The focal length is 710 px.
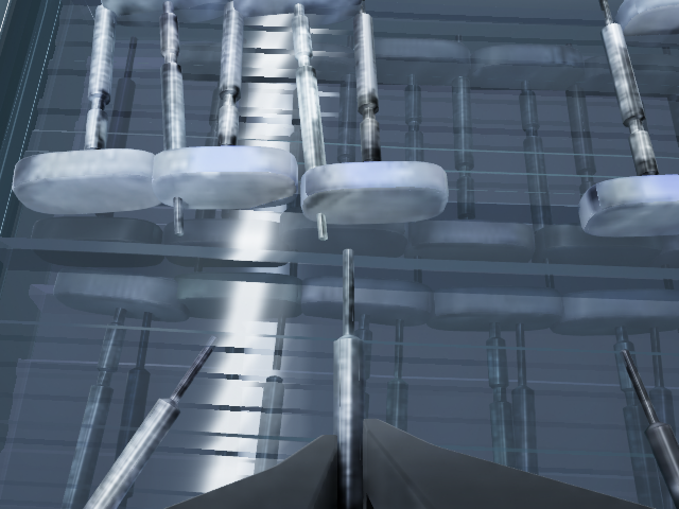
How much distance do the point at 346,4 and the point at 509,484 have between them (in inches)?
6.75

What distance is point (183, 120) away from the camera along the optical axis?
7.49 inches

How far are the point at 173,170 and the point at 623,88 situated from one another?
0.401 feet

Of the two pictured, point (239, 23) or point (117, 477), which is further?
point (239, 23)

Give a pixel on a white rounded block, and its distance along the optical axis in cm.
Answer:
(355, 196), 17.4 cm

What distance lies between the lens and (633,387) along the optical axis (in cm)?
16.5

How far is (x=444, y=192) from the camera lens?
6.87 inches

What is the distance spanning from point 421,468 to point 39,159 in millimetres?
140

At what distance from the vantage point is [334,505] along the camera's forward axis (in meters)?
0.099

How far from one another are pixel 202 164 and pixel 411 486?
0.411 feet

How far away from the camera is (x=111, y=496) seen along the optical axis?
15.2cm

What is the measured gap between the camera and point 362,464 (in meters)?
0.120

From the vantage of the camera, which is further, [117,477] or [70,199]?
[70,199]

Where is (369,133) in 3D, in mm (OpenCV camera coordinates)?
(8, -32, 186)

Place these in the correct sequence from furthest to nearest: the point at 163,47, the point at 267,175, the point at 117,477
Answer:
the point at 163,47 > the point at 267,175 > the point at 117,477

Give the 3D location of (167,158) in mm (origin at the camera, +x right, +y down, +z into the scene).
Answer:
(-43, -24, 175)

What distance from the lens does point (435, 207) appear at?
18.0cm

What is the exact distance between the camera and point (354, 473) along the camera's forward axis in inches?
4.68
